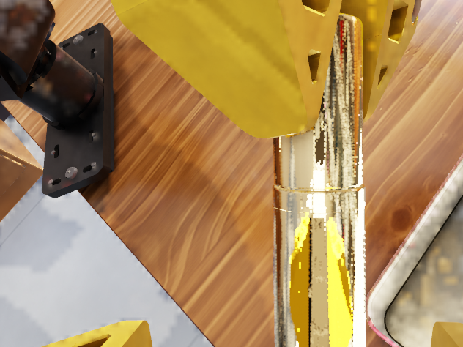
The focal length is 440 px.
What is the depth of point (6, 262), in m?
1.45
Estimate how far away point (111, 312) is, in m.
1.22
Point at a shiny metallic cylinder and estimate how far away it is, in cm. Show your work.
Position in the image: (324, 303)
Edge pixels: (273, 283), (365, 281)
Size in pixels = sqrt((365 - 273)^2 + (283 - 281)^2) = 92 px
Physical size: about 2.0 cm
Depth = focal length * physical size / size in pixels = 440 * 2.0 / 92 = 9.6 cm
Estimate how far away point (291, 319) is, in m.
0.09
